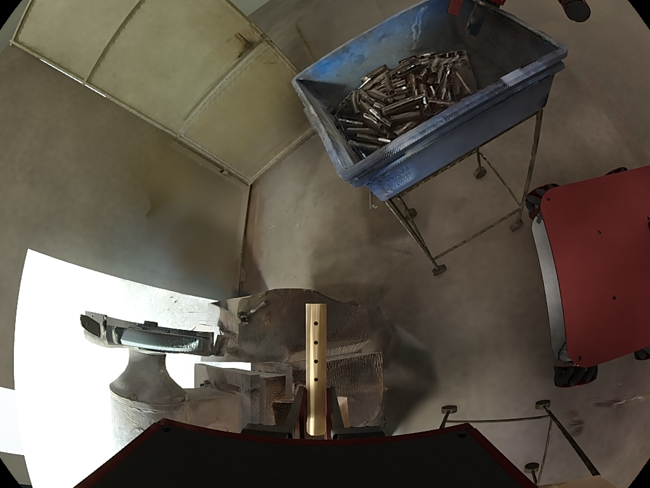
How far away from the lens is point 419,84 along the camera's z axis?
42.3 cm

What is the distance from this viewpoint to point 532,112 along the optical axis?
36.2 cm

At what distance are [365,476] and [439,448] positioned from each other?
3.6 cm

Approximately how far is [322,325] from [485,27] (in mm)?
661

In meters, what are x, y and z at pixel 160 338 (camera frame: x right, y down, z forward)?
(-0.266, 0.154, 0.358)

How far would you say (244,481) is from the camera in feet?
0.220

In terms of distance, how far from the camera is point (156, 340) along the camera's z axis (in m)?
0.353

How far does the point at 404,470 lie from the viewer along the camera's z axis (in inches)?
2.92

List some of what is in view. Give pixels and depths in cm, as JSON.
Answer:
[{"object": "metal stand", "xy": [513, 227], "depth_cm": 88.1}]

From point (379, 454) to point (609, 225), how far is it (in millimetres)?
909

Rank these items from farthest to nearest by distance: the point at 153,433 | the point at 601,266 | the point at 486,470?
the point at 601,266, the point at 153,433, the point at 486,470

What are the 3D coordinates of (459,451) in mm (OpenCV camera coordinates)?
(57, 88, 79)

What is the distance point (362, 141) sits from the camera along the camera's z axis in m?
0.490

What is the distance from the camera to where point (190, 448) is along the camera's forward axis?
8.2cm

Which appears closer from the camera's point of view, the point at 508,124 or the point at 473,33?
the point at 473,33

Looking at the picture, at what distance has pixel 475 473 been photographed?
0.206ft

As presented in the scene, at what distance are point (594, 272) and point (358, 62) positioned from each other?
844 millimetres

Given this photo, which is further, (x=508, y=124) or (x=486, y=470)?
(x=508, y=124)
